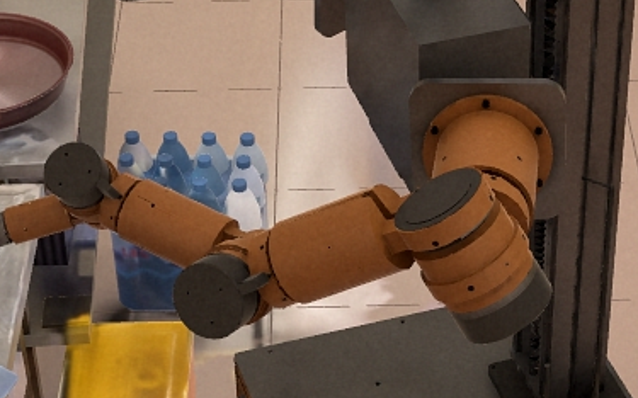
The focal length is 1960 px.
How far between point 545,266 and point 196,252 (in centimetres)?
80.6

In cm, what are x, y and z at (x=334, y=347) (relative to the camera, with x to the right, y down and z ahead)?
(2.6, 25.4, 334.3)

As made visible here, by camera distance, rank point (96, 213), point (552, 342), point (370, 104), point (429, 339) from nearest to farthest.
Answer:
point (96, 213)
point (370, 104)
point (552, 342)
point (429, 339)

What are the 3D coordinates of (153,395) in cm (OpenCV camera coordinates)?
(-28.8, 34.3, 342.3)

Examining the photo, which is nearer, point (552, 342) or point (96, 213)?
point (96, 213)

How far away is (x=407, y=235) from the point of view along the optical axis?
2.270 meters

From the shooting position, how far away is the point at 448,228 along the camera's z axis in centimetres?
224.4

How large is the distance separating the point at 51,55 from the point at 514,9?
44.10 inches

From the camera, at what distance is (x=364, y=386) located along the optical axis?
128.38 inches

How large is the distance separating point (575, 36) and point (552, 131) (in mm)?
258

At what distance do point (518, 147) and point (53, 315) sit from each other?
1.279 meters

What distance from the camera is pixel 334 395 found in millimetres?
3247

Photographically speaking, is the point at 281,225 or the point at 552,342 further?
the point at 552,342

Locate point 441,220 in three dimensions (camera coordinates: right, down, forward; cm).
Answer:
(14.0, 2.4, 224.2)

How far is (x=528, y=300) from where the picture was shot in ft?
7.539

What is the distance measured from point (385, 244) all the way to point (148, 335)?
4.339 feet

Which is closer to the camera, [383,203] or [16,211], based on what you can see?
[383,203]

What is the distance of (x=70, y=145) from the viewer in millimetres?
2525

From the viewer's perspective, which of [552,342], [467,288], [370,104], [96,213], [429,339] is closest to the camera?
[467,288]

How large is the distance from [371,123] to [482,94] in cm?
37.9

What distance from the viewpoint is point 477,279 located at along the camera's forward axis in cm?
226.6

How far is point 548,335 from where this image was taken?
10.040ft

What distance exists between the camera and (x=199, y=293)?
7.807 feet
